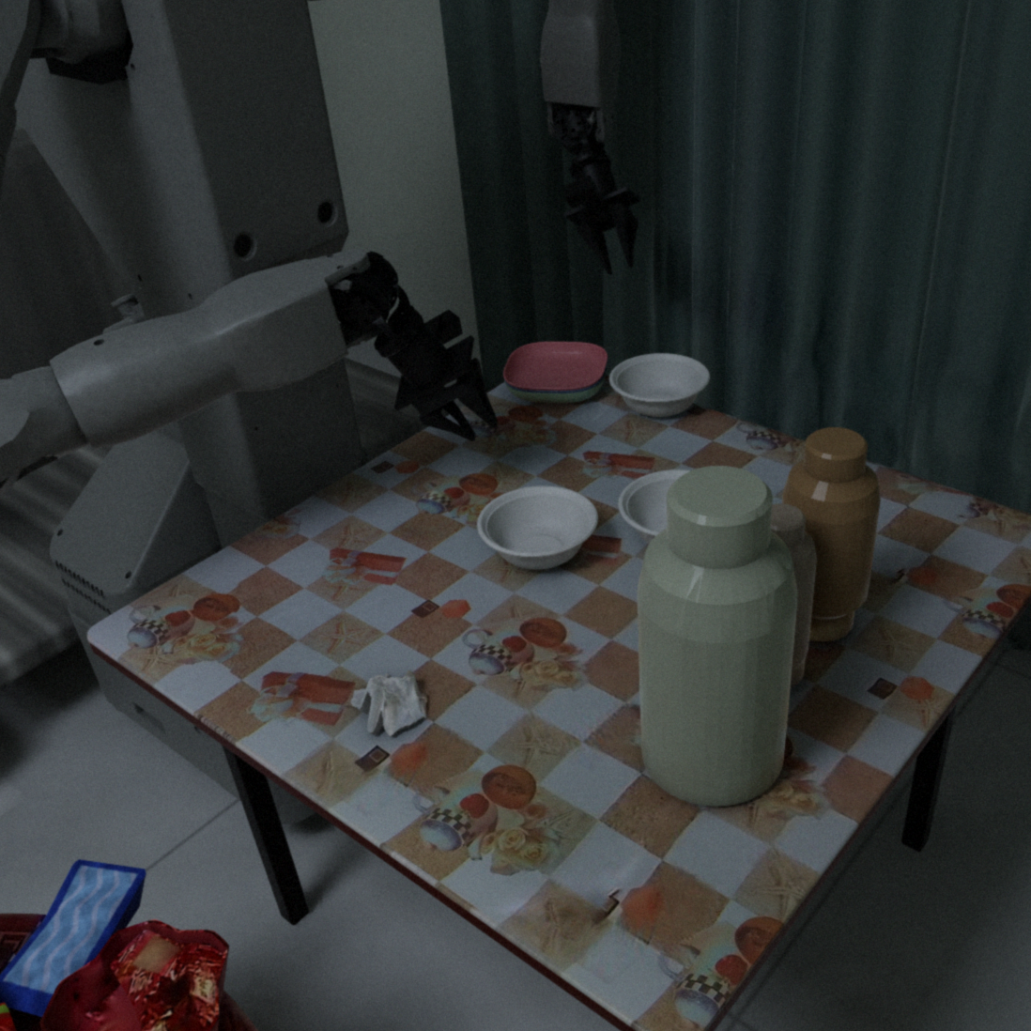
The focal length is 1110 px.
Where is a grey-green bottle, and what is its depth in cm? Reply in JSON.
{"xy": [706, 657], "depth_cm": 86.4}
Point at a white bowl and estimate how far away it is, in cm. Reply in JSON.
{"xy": [526, 537], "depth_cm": 130.6}
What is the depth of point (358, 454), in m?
1.566
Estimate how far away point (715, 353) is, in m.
1.986
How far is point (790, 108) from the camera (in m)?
1.669
